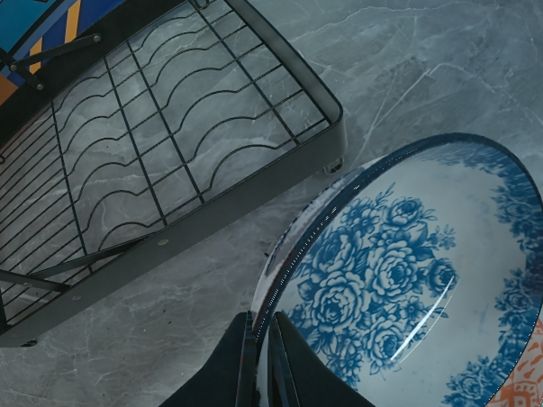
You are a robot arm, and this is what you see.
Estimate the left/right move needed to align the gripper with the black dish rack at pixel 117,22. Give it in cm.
About 16.2 centimetres to the left, I think.
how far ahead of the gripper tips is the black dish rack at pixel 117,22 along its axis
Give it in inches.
13.2 inches or so.
